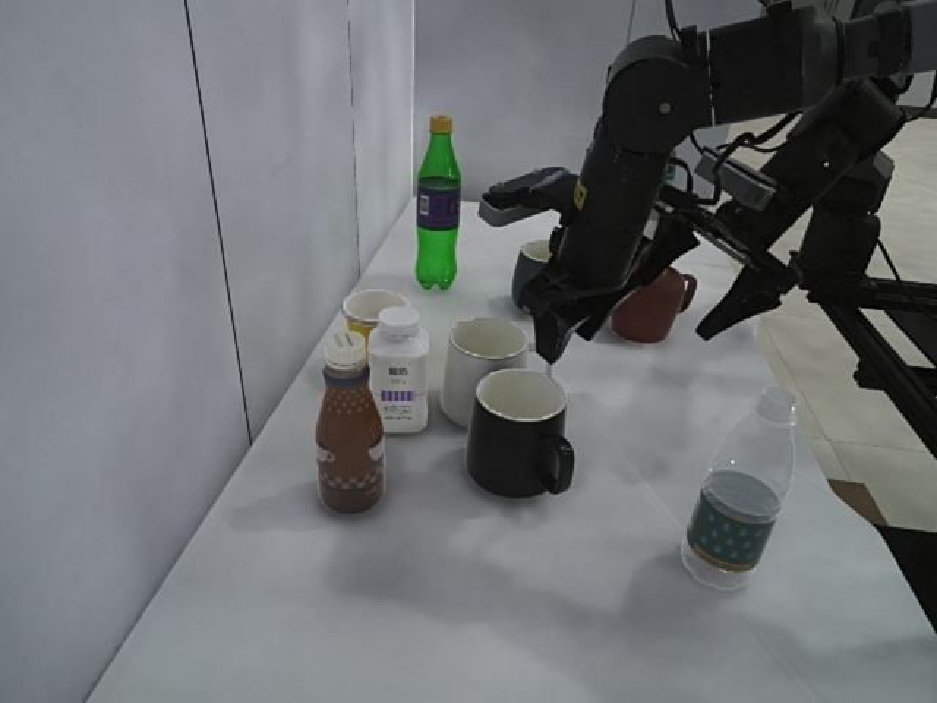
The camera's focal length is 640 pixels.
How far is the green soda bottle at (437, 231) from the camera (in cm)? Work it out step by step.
True span ≈ 20.9 cm
Edges: (436, 285), (439, 133)
Span in pixels = √((439 − 436)² + (285 − 133)²) = 152 px
Depth = focal length × true span / span in pixels = 640 × 20.9 / 152 = 88.0 cm
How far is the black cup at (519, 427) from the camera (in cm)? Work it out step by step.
True span ≈ 12.2 cm
Edges: (519, 369), (519, 499)
Span in pixels = 499 − 369 = 130 px
Depth = focal length × true span / span in pixels = 640 × 12.2 / 130 = 60.1 cm
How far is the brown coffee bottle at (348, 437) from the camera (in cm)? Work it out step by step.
True span ≈ 5.6 cm
Edges: (315, 437), (383, 437)
Span in pixels = 383 − 315 = 68 px
Depth = focal length × true span / span in pixels = 640 × 5.6 / 68 = 52.7 cm
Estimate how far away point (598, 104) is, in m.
1.208
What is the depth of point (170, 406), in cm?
48.1
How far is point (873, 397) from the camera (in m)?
2.048
